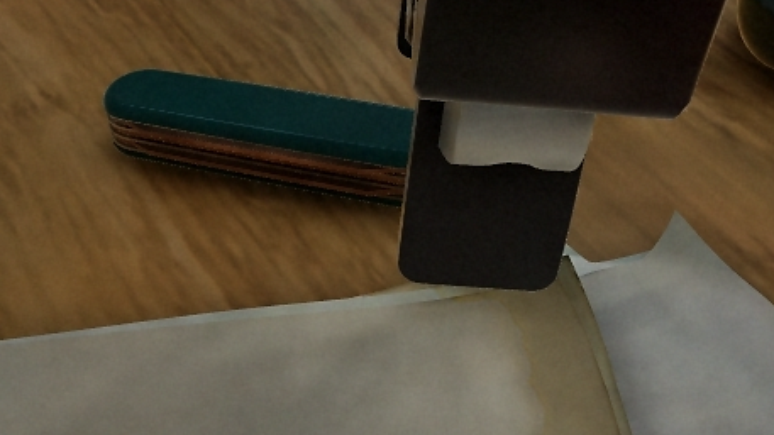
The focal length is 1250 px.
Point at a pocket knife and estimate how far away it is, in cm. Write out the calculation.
Location: (300, 158)
Edges: (248, 179), (263, 84)
Apparent span = sqrt((263 - 248)^2 + (179 - 84)^2) = 96 px
Actual span: about 2.3 cm
Distance from the camera = focal length * actual span / apparent span = 1250 * 2.3 / 96 = 29.9 cm
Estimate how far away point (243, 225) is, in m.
0.281
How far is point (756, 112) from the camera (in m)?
0.293
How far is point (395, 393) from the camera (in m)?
0.221
